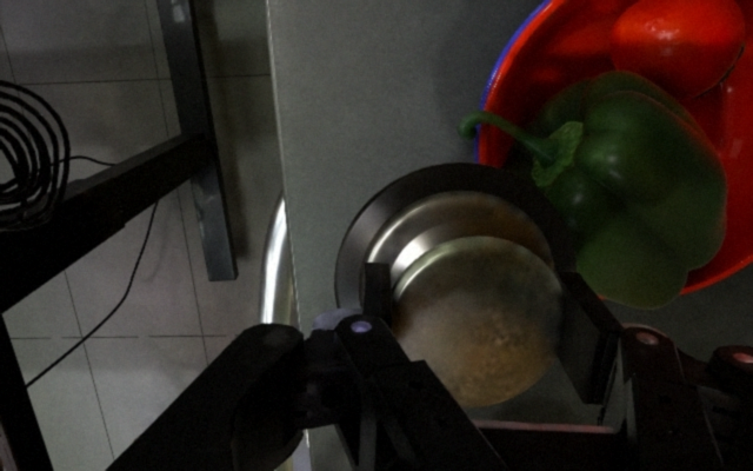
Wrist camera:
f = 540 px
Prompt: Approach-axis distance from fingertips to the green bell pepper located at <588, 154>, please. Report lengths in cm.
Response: About 2.8 cm.

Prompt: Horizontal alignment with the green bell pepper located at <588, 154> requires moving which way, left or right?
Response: Looks like right.

